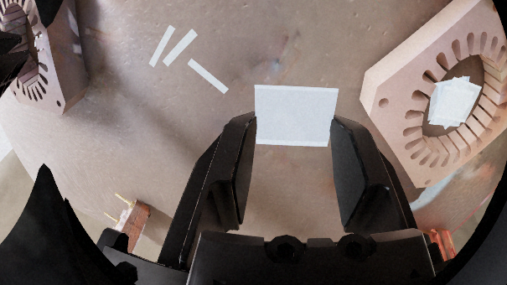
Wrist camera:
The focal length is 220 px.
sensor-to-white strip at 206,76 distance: 0.14 metres.
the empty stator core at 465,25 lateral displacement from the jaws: Right 0.10 metres.
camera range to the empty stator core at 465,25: 0.08 metres.
